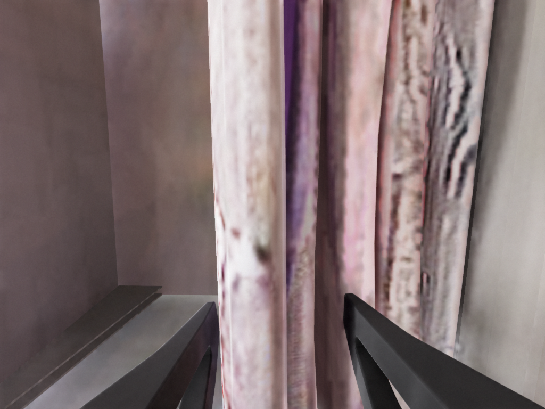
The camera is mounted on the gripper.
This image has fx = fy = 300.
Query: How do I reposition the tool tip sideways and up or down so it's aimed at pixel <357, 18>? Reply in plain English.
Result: The offset is 0.034 m right and 0.101 m up.
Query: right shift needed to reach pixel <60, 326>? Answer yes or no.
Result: No.
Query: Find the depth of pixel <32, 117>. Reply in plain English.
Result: 0.329 m from the camera.
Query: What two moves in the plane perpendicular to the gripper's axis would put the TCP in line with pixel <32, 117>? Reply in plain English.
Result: The alignment correction needed for pixel <32, 117> in the end effector's frame is 0.261 m left and 0.038 m up.
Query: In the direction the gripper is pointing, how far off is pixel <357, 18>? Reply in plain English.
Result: Approximately 0.057 m.
